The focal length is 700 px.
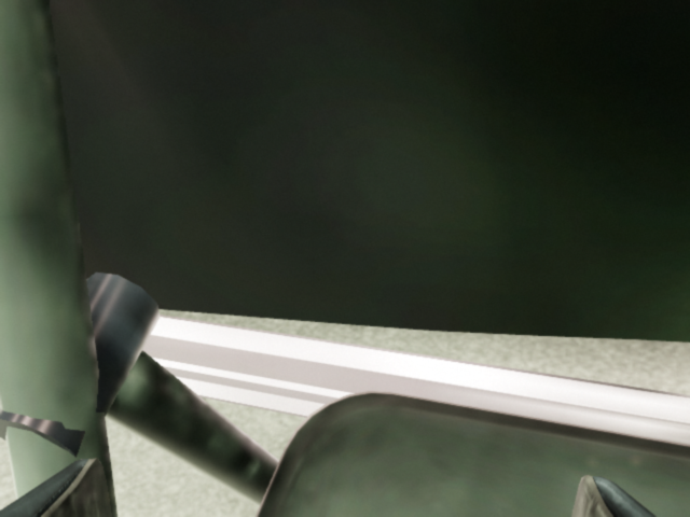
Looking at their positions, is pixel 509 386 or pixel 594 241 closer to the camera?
pixel 594 241

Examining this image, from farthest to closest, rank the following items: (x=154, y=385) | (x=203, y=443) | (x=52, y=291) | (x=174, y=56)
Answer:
(x=174, y=56)
(x=203, y=443)
(x=154, y=385)
(x=52, y=291)

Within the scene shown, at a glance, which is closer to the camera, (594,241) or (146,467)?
(594,241)

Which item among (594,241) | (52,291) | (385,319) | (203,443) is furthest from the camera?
(385,319)

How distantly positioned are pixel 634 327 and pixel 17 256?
0.589 metres

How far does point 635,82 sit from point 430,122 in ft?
0.449

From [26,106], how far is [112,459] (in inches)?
27.41

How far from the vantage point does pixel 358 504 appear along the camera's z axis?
0.237 metres

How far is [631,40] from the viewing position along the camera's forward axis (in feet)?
1.371

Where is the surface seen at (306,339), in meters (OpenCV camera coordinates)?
(-0.044, 0.093, 0.798)

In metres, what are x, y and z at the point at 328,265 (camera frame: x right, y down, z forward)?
(-0.016, 0.007, 0.662)

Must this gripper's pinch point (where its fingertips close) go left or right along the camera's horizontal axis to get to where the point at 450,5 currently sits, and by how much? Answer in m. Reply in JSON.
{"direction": "right", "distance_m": 0.065}

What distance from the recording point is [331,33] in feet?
1.568

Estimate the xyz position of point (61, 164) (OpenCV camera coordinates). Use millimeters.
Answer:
(-61, -21, 152)

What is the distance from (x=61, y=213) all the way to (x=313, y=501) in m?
0.141

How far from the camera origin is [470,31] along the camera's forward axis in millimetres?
429

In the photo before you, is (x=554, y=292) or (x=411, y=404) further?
(x=554, y=292)

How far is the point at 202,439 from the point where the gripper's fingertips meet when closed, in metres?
0.140

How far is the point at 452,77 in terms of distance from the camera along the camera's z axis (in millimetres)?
462

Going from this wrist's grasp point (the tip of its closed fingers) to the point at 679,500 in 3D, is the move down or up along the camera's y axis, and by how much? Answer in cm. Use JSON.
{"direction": "down", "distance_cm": 4.3}

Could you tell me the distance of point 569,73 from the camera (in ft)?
1.436

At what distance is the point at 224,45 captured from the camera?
494 millimetres

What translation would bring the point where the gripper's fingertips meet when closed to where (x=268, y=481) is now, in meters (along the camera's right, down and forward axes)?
(-0.029, 0.055, 0.184)

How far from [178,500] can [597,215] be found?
49.5cm

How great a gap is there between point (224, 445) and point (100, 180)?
0.469 meters

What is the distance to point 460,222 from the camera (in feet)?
1.891

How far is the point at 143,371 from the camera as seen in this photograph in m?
0.191
